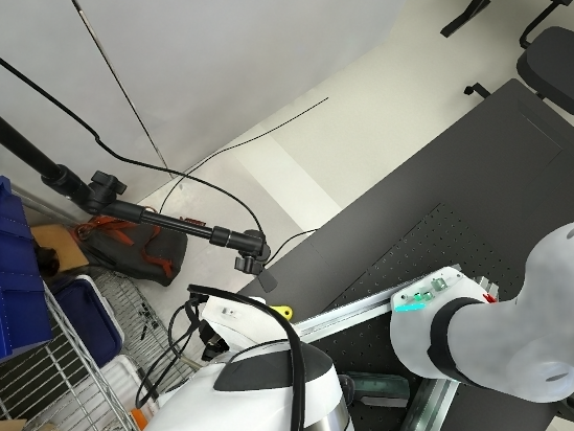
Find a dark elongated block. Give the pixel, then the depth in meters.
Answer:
[398, 388], 0.512 meters

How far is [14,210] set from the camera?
55.0cm

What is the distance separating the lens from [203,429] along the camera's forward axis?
0.631 ft

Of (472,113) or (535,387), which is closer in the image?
(535,387)

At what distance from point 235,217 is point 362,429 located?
1075mm

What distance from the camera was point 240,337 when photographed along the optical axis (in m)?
0.35

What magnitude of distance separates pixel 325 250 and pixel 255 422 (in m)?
0.45

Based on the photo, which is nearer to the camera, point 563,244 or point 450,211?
point 563,244

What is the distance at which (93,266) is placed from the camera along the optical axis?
1.03 meters

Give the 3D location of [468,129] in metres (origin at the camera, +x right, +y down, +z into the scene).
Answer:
(0.525, -0.249, 0.815)

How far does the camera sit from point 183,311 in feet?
4.06

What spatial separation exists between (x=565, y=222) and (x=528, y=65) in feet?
3.45

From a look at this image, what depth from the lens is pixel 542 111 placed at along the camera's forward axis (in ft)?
2.89

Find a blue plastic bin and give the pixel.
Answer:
(22, 312)

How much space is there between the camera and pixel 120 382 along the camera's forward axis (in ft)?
2.81

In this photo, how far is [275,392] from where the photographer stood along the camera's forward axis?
214mm

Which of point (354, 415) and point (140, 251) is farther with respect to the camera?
point (140, 251)

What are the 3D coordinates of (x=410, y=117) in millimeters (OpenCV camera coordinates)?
(788, -626, 1795)

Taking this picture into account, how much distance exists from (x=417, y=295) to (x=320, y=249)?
0.21m
